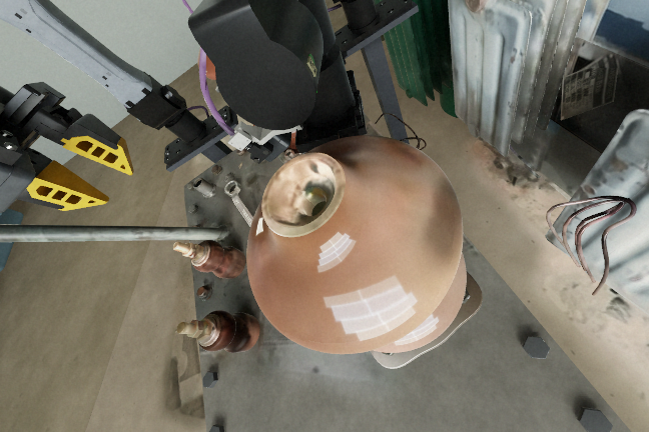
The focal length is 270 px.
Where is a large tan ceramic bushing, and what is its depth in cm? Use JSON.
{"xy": [391, 273], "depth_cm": 11.5}
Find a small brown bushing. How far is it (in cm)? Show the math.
Location: (226, 326)
Edges: (177, 329), (259, 333)
Apparent size = sqrt((259 - 177)**2 + (333 - 329)**2) = 82 px
Physical size ~ 10.4 cm
Distance from the camera = focal length * physical size / apparent size = 270 * 10.4 / 82 = 34.2 cm
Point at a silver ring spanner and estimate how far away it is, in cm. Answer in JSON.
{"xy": [234, 197], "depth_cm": 47.8}
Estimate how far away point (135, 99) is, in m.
0.502
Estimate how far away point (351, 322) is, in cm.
11.8
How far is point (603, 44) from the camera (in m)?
0.551
